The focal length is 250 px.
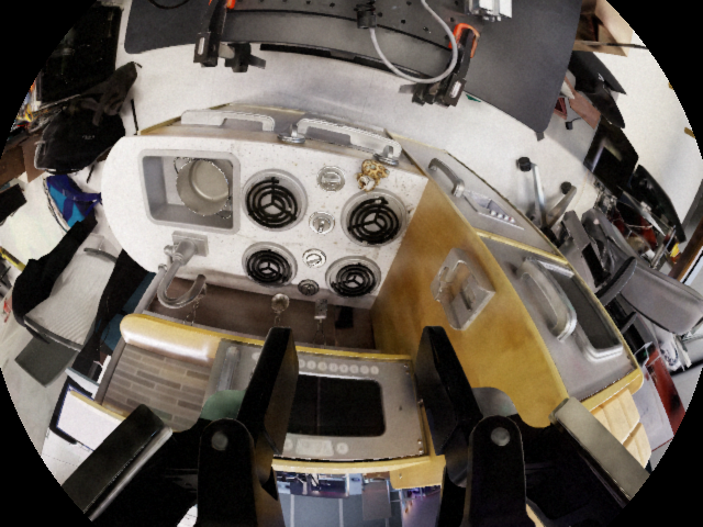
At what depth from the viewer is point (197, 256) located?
54.0cm

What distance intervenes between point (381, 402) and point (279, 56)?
106.2 cm

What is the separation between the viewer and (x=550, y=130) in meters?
0.831

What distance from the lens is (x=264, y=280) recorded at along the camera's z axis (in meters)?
0.584

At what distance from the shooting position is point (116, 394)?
11.34 inches

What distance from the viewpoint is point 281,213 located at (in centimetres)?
46.6

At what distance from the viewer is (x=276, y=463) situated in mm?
230

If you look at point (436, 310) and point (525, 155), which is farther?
point (525, 155)

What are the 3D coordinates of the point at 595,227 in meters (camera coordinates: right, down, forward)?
(0.951, -0.139, 0.647)

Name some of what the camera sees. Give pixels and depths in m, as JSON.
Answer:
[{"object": "chair", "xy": [598, 234], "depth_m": 0.633}, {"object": "metal handle", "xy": [268, 123], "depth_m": 0.478}, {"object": "grey door", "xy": [559, 326], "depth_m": 0.185}, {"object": "blue holdall", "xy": [74, 198], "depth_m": 0.804}]

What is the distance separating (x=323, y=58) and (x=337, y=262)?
2.466 feet

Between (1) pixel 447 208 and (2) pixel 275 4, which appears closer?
(2) pixel 275 4

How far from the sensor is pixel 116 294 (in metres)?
0.522

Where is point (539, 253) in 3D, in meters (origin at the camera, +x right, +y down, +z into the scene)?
(0.316, -0.018, 0.342)

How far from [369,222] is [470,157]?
2.542 feet

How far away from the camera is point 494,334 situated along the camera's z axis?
0.230 m

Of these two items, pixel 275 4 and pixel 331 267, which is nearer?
pixel 275 4

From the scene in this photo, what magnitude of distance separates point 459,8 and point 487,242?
0.297 m
